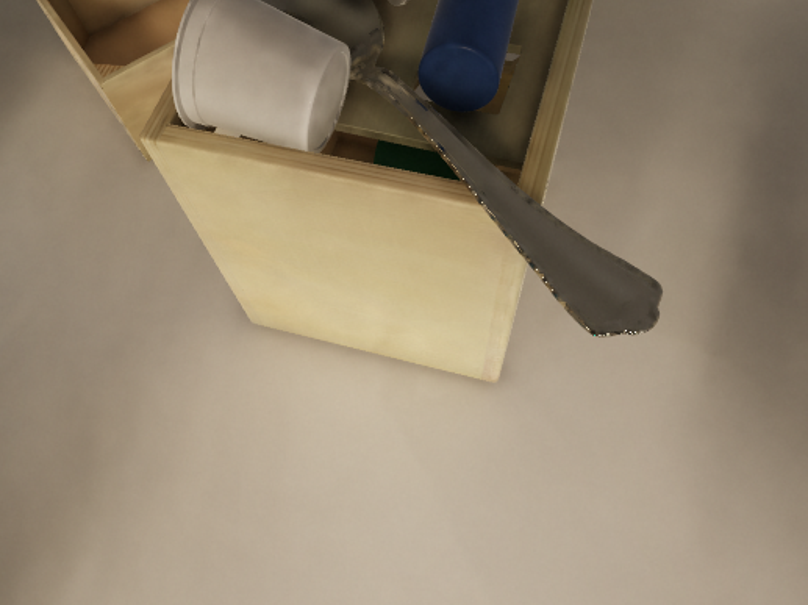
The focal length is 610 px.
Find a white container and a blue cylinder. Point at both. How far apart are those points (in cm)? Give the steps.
White container: pixel (227, 53), depth ≈ 18.9 cm
Blue cylinder: pixel (486, 17), depth ≈ 20.4 cm
Gap across the image ≈ 8.5 cm
Depth gap = 20.4 - 18.9 = 1.5 cm
Distance = √(gap across the image² + depth gap²) = √(8.5² + 1.5²) = 8.6 cm
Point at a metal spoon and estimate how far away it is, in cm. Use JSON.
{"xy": [586, 271], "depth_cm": 17.7}
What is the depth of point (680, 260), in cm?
34.0
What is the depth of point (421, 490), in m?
0.303
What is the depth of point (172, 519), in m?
0.306
